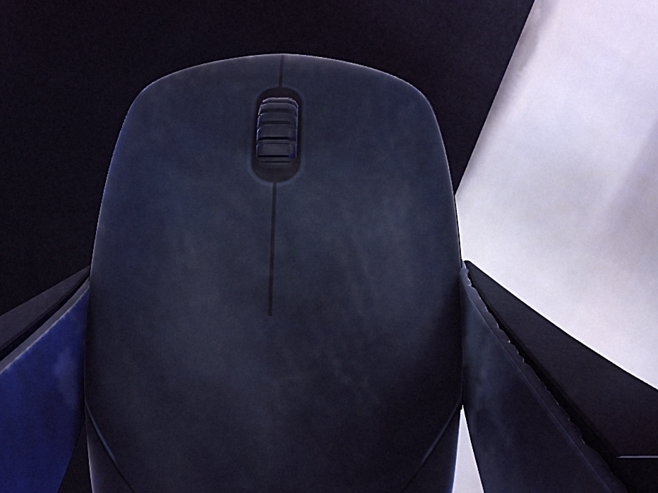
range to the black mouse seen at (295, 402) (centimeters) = 9.4
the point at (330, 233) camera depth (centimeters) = 10.4
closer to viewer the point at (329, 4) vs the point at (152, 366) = point at (152, 366)
